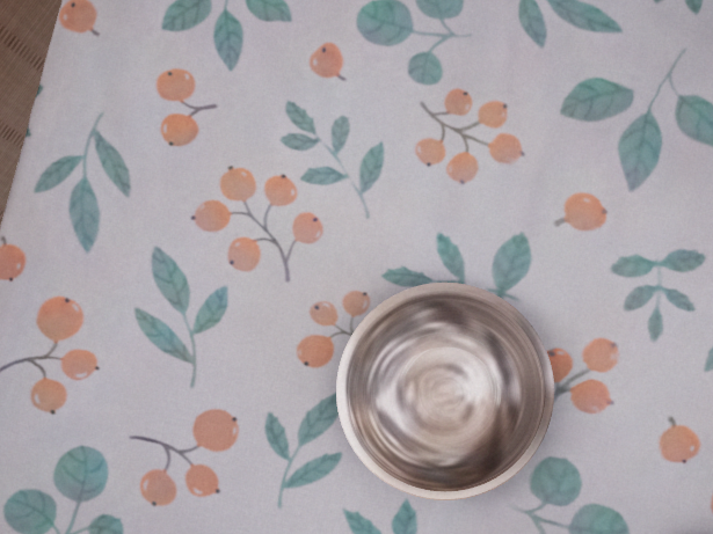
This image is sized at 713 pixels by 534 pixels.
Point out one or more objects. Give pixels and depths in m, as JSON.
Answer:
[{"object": "silver metal bowl", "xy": [488, 386], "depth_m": 1.184}]

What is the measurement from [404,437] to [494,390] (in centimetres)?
6.4

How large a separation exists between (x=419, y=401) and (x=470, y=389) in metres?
0.033

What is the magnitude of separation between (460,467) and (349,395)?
84 mm

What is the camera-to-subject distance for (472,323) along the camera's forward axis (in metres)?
1.177

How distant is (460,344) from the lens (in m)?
1.187

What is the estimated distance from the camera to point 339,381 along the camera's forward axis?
1141mm

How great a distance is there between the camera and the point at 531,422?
1.149 m

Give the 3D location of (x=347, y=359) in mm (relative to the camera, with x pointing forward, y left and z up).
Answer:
(1142, 6, -56)

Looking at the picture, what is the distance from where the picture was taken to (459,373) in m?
1.186

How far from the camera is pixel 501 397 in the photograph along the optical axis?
118.1 centimetres

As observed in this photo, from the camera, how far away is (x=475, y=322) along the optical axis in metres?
1.175

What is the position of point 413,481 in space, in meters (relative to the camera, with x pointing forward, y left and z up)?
(1.143, -0.034, -0.130)

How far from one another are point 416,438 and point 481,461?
0.045 meters

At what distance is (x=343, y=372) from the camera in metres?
1.141
